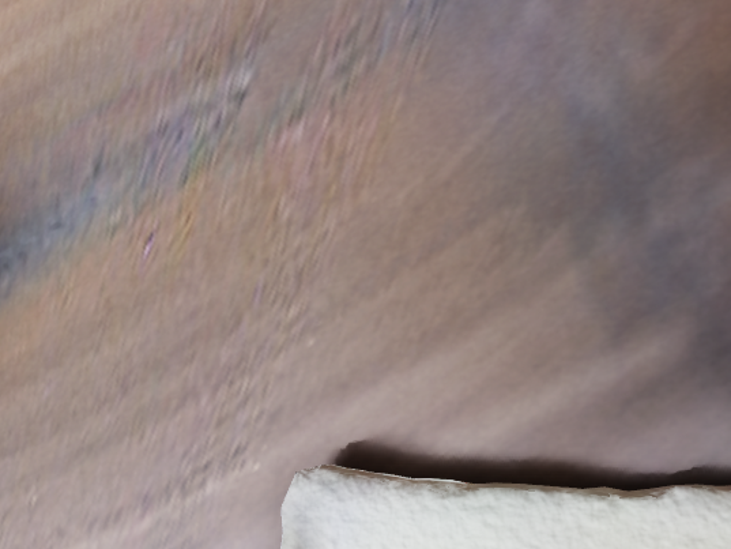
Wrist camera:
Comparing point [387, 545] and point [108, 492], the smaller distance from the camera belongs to point [387, 545].
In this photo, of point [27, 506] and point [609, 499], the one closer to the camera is point [609, 499].
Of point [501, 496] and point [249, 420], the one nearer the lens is point [501, 496].
